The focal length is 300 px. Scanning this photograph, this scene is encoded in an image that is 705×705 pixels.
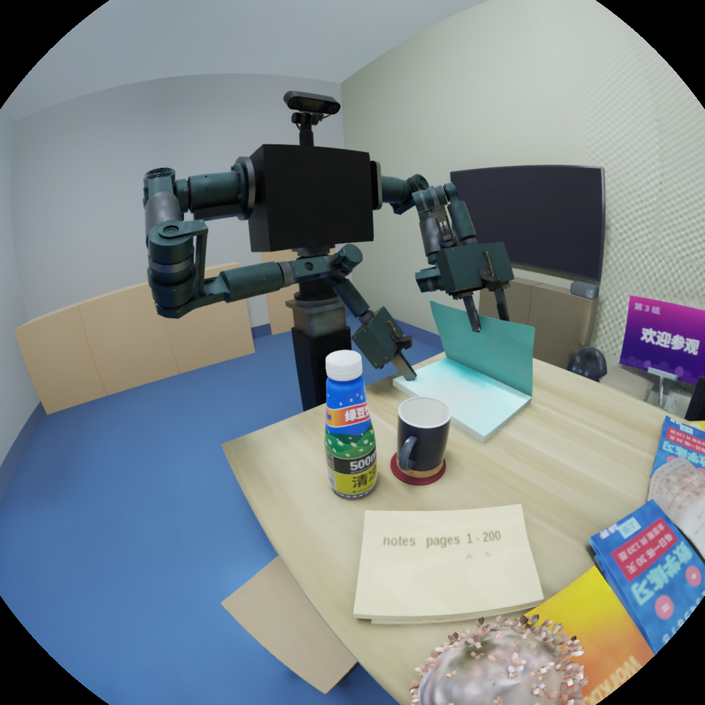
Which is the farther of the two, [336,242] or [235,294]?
[336,242]

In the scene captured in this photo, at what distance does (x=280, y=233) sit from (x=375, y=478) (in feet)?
1.836

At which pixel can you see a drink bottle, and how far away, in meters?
(353, 461), 0.354 meters

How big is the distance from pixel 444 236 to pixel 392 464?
524 mm

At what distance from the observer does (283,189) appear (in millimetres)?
606

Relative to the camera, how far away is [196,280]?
384mm

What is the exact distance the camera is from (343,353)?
0.339 meters

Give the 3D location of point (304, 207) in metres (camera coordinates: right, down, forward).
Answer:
(-0.117, -0.353, 0.653)

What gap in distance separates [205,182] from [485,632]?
2.641 feet

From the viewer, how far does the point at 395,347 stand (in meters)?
0.616

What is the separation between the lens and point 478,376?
2.154ft

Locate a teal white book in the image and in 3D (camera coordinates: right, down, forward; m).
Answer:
[498, 379], at (0.337, 0.062, 0.622)

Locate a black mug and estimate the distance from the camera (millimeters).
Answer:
(415, 412), 449 millimeters

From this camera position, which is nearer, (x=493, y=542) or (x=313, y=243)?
(x=493, y=542)

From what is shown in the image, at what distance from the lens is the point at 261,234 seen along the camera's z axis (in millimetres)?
664

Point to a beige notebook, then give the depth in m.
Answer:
(435, 560), 0.257 m

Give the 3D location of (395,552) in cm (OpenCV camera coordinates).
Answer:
(4.7, 22.2, 27.4)

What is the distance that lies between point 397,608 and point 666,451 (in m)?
0.577

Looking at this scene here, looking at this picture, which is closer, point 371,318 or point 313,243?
point 371,318

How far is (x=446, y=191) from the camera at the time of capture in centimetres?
52.8

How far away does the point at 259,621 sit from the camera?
39.3 centimetres

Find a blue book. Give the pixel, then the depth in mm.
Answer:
[630,536], 207 mm

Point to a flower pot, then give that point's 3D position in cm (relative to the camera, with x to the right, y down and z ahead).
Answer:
(484, 657), at (7.5, 17.3, 9.0)
